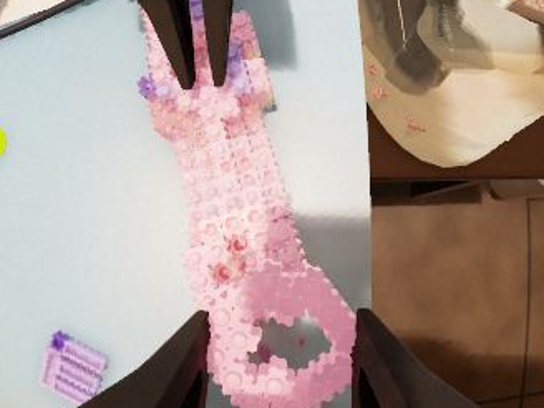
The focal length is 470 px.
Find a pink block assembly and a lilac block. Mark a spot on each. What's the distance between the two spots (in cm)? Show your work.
Pink block assembly: at (302, 292), depth ≈ 11.0 cm
Lilac block: at (72, 388), depth ≈ 19.9 cm
Offset in the image plane ≈ 12.2 cm
Depth offset = 19.9 − 11.0 = 8.9 cm
Total distance = √(offset in the image plane² + depth offset²) = √(12.2² + 8.9²) = 15.1 cm
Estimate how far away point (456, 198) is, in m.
0.928
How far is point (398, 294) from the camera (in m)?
0.919
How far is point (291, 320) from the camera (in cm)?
11.0
